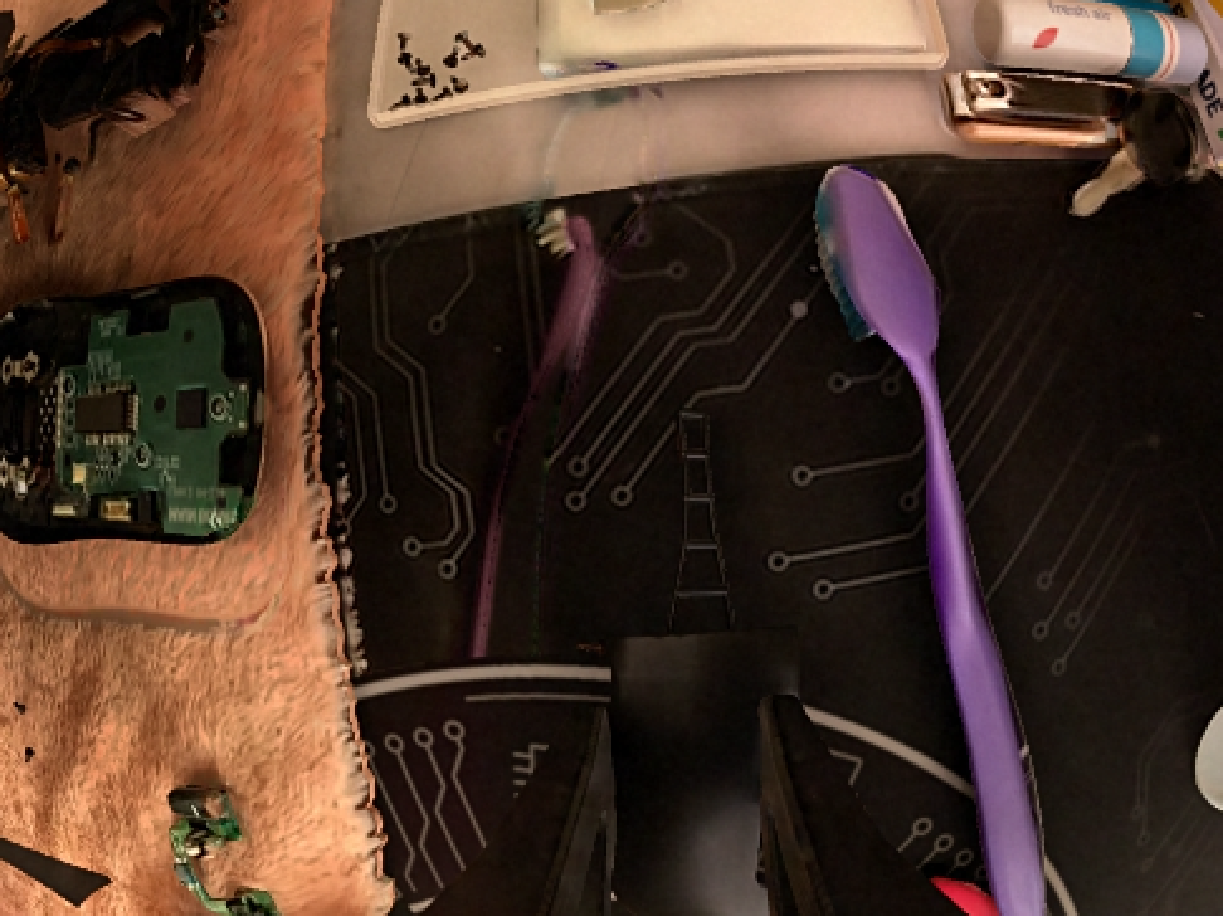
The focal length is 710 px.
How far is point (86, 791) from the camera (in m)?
0.11
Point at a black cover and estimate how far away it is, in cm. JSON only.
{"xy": [695, 887], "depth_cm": 9.6}
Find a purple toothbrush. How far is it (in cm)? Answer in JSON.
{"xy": [887, 293], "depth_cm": 11.1}
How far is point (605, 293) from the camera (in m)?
0.13
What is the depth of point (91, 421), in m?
0.11
